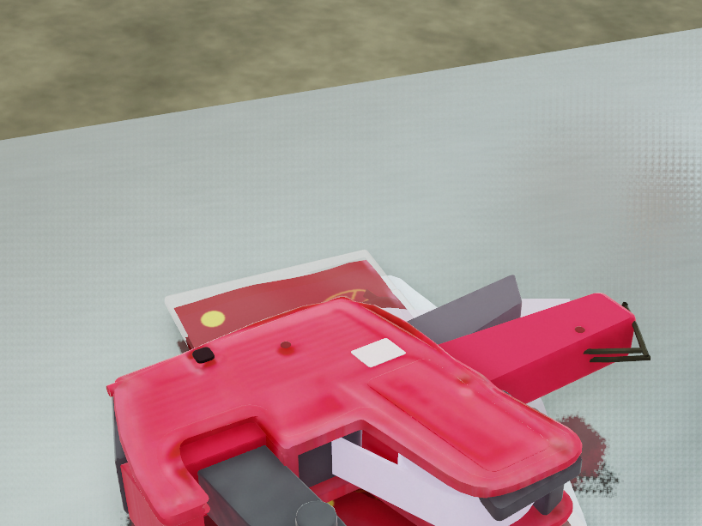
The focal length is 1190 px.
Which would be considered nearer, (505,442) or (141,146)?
(505,442)

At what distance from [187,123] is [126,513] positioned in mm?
326

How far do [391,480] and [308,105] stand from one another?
14.69 inches

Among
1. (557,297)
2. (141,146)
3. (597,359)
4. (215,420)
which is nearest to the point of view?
(215,420)

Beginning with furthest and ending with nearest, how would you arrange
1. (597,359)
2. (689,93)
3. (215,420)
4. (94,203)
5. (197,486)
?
1. (689,93)
2. (94,203)
3. (597,359)
4. (215,420)
5. (197,486)

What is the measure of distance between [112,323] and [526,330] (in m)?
0.21

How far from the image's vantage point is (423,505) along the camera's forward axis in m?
0.48

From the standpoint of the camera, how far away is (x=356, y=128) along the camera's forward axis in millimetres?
776

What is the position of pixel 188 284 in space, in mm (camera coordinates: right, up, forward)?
(-87, -11, 640)

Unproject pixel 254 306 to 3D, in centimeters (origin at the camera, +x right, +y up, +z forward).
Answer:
(-4.9, -2.2, 60.6)

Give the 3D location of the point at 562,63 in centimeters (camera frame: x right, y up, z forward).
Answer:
(15.2, 14.3, 85.8)

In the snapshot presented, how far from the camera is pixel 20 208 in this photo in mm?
690

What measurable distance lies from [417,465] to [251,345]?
9.7 cm

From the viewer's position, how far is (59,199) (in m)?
0.70

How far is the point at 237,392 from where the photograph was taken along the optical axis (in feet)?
1.63

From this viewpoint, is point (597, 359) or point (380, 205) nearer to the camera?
point (597, 359)

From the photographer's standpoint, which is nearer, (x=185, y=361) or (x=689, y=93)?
(x=185, y=361)

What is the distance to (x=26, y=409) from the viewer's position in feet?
1.84

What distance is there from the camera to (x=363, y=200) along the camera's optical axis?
0.71 meters

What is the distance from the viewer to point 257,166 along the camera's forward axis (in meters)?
0.73

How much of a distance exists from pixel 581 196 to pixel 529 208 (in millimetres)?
37

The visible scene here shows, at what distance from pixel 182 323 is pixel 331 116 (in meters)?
0.24

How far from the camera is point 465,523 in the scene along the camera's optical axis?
47.2 centimetres
